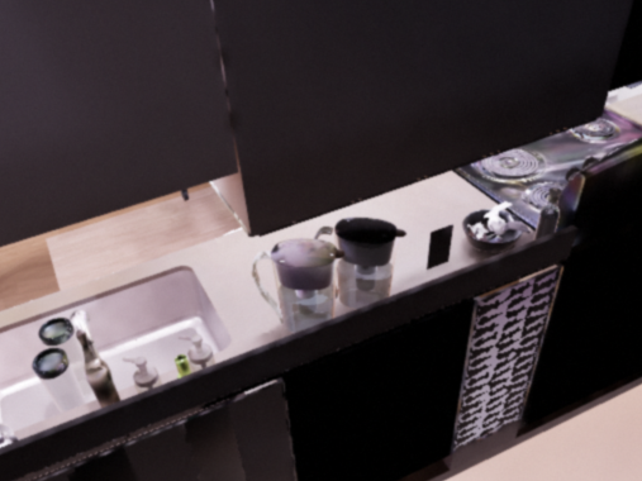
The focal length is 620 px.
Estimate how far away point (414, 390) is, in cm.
191.7
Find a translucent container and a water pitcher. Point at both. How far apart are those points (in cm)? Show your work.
Translucent container: at (72, 396), depth ≈ 169.1 cm
Water pitcher: at (294, 266), depth ≈ 148.8 cm
Gap in the image plane ≈ 69.6 cm
Depth gap = 169.1 − 148.8 = 20.3 cm
Total distance = √(gap in the image plane² + depth gap²) = √(69.6² + 20.3²) = 72.5 cm
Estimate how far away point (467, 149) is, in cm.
137.7
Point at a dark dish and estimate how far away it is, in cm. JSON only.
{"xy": [513, 238], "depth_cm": 186.8}
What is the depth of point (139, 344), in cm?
201.0
